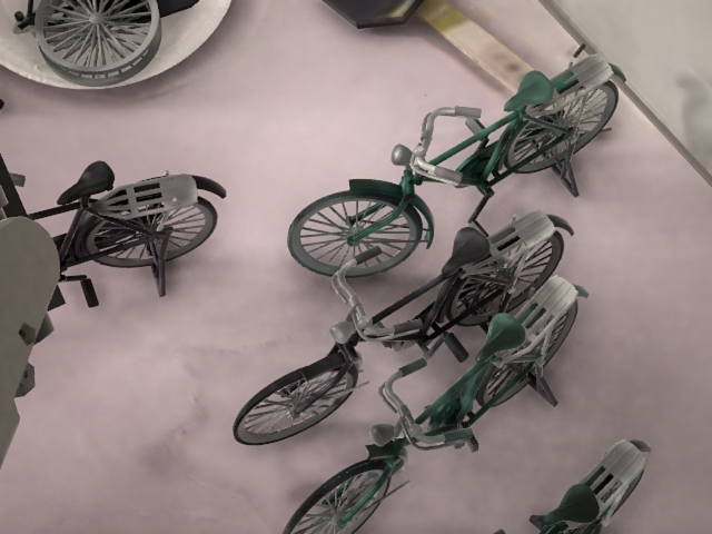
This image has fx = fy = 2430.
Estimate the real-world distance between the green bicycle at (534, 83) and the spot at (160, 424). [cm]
Somewhere around 23.9 cm.
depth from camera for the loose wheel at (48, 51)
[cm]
Roughly 122.9 cm.
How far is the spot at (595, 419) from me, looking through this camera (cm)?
That's 115.0 cm.
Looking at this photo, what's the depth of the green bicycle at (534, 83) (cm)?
The depth is 112.7 cm.
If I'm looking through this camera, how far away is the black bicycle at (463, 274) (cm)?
The black bicycle at (463, 274) sits about 110.1 cm away.
